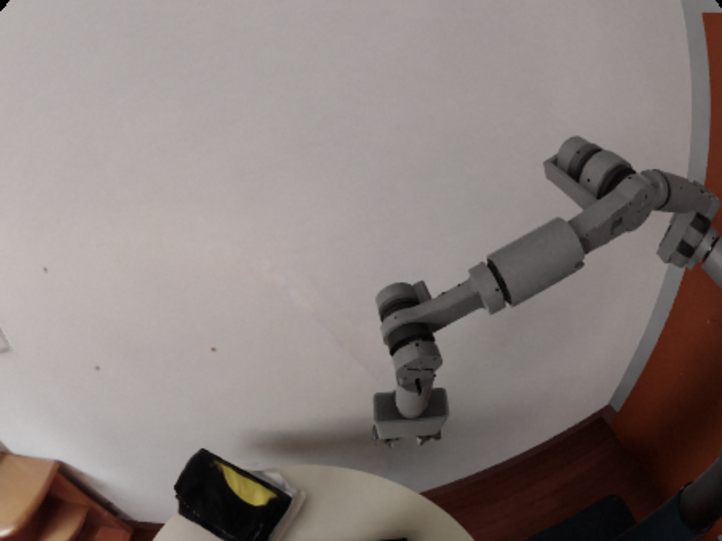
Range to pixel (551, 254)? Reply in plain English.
In this image, the depth of pixel (551, 254) is roughly 24.4 centimeters.
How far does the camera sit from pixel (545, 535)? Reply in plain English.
The estimated depth of pixel (545, 535) from the camera is 69.7 centimeters.
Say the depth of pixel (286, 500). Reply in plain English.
Measured from the camera, pixel (286, 500) is 53.8 centimeters away.
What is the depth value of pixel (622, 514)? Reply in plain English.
Pixel (622, 514) lies at roughly 63.8 centimeters from the camera.
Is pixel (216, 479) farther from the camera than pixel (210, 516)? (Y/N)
Y
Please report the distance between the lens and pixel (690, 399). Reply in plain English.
Relative to the camera, pixel (690, 399) sits at a depth of 72.5 centimeters.
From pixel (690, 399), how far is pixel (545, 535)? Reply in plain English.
The distance from pixel (690, 399) to pixel (545, 535) is 88.1 centimeters.
